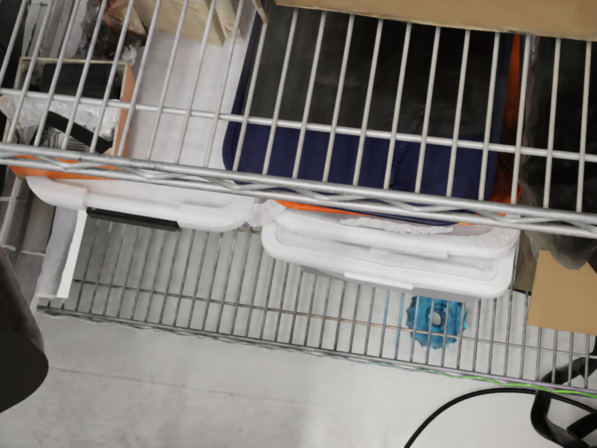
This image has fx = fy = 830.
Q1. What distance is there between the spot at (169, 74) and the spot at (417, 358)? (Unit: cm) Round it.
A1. Estimated: 76 centimetres.

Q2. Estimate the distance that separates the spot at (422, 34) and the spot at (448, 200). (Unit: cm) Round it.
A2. Around 51 centimetres.

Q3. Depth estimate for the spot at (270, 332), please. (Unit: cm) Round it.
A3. Estimated at 126 centimetres.

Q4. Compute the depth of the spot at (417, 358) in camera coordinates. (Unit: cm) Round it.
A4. The spot at (417, 358) sits about 123 centimetres away.

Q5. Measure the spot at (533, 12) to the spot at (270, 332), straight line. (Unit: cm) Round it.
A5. Estimated: 81 centimetres.

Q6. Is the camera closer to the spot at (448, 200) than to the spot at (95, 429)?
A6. yes

